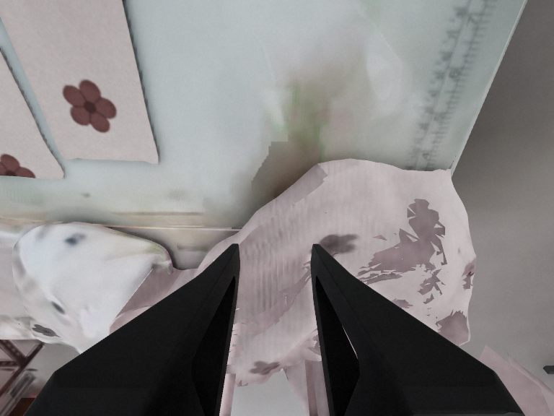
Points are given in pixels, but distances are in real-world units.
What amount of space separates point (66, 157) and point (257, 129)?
134 mm

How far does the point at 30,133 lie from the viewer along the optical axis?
0.161 m

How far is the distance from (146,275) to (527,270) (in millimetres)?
1923

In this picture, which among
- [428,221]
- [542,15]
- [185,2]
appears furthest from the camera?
[542,15]

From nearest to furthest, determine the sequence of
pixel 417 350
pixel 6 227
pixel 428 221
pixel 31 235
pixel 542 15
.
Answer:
pixel 417 350 < pixel 428 221 < pixel 31 235 < pixel 6 227 < pixel 542 15

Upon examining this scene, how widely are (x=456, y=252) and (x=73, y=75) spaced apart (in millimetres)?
262

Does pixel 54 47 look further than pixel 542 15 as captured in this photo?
No

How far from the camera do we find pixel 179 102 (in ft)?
0.507

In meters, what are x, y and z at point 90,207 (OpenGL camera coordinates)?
(-0.150, 0.000, -0.195)

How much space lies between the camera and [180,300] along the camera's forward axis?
0.210 feet

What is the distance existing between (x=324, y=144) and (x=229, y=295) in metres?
0.119

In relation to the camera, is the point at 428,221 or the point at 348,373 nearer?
the point at 348,373

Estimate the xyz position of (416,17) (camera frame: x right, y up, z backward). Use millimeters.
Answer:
(77, 104, -133)

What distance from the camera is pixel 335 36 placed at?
137 mm

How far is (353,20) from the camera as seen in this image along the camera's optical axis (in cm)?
13.3

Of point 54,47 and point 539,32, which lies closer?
point 54,47

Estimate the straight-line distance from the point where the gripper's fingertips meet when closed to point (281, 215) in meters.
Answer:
0.045

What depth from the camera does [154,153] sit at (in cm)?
16.7

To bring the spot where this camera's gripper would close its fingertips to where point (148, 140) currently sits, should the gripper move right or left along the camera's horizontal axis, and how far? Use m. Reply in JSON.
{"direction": "left", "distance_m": 0.086}

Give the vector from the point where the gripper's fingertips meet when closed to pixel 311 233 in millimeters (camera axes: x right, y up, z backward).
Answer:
(24, 5, -48)

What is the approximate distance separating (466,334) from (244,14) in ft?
0.814

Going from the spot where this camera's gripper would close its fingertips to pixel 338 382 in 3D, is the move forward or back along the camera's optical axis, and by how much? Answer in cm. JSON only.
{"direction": "back", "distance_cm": 3.3}

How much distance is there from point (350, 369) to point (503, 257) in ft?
5.623

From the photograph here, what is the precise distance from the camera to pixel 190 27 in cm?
13.4

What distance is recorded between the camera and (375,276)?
6.96 inches

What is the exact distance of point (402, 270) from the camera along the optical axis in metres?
0.160

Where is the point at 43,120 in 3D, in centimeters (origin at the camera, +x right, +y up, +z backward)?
(-15.4, 5.8, -15.9)
